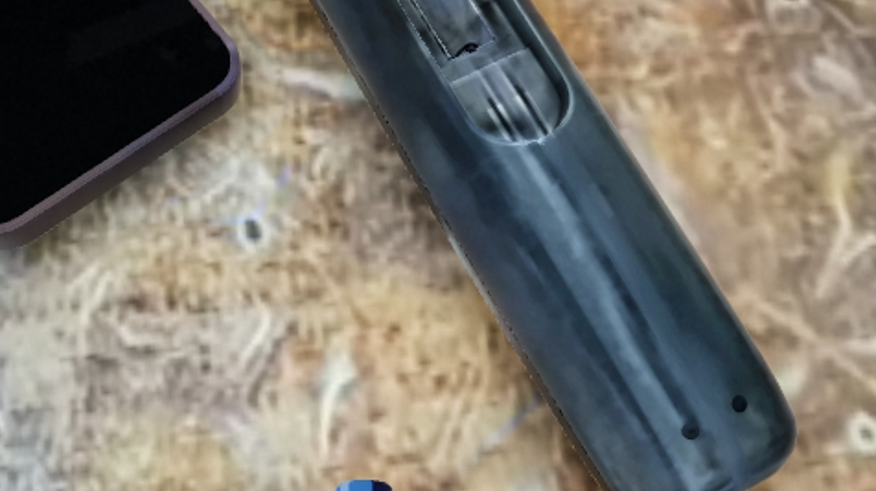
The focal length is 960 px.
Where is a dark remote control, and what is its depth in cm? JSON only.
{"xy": [600, 304], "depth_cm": 20.1}
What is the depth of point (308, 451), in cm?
21.5
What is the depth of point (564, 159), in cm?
20.7
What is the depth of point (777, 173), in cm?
23.9
